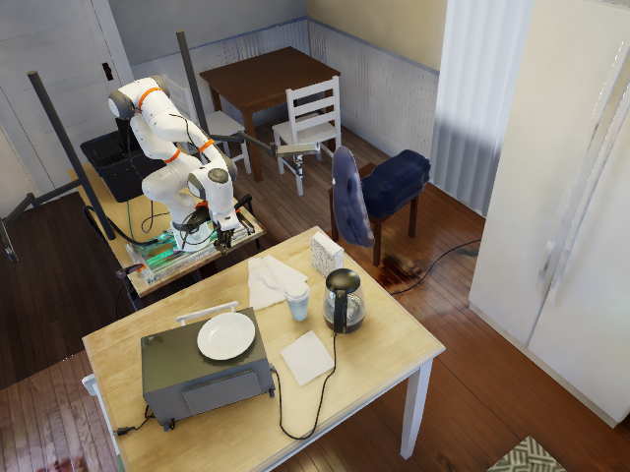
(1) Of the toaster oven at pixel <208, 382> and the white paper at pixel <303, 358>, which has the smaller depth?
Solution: The toaster oven
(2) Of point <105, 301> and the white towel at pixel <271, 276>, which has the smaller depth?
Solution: The white towel at pixel <271, 276>
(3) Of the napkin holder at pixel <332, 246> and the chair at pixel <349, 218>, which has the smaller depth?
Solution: The napkin holder
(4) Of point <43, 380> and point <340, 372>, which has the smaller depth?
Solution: Point <340, 372>
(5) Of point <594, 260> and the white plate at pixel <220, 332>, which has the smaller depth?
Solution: The white plate at pixel <220, 332>
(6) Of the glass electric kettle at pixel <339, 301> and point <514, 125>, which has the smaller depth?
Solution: The glass electric kettle at pixel <339, 301>
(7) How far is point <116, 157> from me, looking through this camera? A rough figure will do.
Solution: 2.3m
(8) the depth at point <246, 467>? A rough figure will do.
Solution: 1.3m
